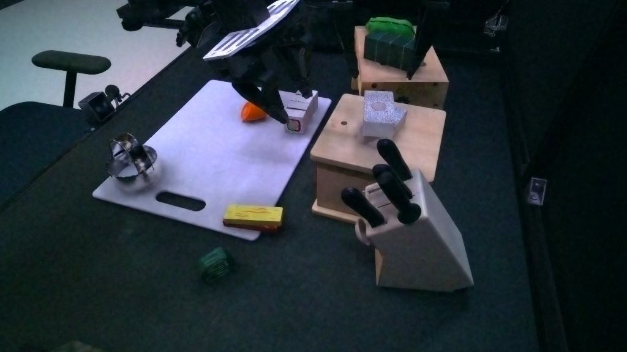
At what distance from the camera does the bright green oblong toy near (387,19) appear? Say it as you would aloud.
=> Six hundred thirty millimetres.
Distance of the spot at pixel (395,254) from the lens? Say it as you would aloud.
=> Three hundred eighty-two millimetres.
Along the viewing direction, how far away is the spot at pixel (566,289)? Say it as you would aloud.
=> Four hundred ten millimetres.
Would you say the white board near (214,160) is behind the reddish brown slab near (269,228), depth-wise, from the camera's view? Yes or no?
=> Yes.
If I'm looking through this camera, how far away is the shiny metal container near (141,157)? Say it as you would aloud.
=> Five hundred twenty-six millimetres.
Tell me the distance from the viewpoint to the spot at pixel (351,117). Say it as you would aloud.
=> Five hundred one millimetres.
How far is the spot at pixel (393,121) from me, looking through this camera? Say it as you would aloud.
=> Four hundred twenty millimetres.
